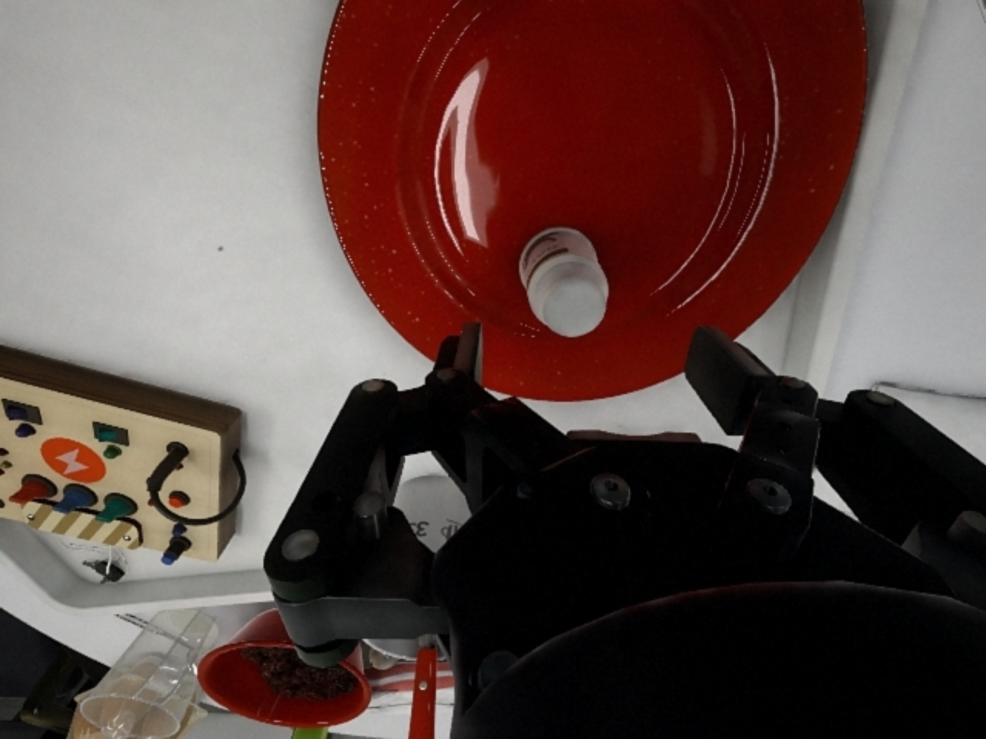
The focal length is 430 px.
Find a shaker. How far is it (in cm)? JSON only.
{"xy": [576, 284], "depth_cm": 18.8}
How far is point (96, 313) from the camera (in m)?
0.278
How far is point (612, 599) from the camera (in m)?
0.064
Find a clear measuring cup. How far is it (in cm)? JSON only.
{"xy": [157, 670], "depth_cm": 36.1}
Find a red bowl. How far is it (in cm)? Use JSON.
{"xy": [224, 676], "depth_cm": 43.0}
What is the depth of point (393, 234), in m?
0.235
